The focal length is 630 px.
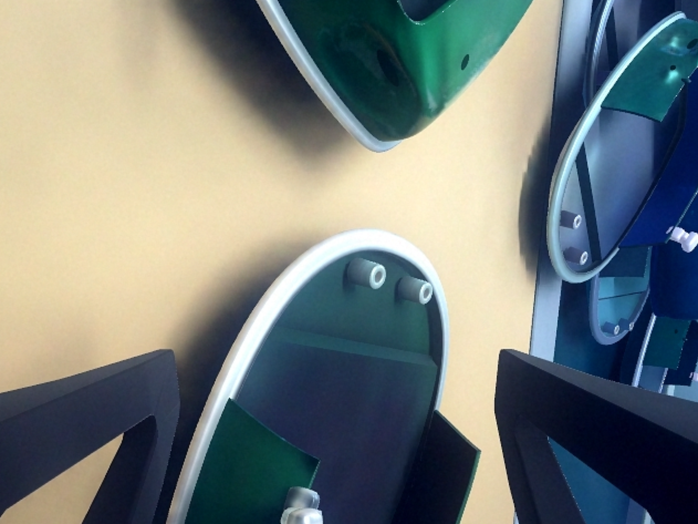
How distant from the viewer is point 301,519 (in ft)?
0.530

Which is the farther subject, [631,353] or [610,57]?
[631,353]

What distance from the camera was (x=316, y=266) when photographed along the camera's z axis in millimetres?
210

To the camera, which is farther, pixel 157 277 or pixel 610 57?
pixel 610 57

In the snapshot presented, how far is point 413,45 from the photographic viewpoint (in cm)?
17.7

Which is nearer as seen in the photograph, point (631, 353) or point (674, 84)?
point (674, 84)

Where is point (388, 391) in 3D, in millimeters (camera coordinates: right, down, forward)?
(17, 54, 262)

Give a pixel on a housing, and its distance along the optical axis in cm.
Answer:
(649, 153), 45.4 cm

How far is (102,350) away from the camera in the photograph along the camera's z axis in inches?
7.62

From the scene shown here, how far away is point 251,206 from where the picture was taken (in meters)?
0.227

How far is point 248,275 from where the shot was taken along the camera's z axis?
232 mm

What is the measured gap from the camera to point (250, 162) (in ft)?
0.728

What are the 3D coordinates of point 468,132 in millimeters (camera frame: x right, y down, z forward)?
(62, -67, 326)

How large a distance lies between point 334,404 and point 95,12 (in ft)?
0.498

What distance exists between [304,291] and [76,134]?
3.44 inches

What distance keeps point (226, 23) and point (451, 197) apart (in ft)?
0.531

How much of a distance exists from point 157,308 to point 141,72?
7.4 centimetres

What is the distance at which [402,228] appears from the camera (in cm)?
30.0
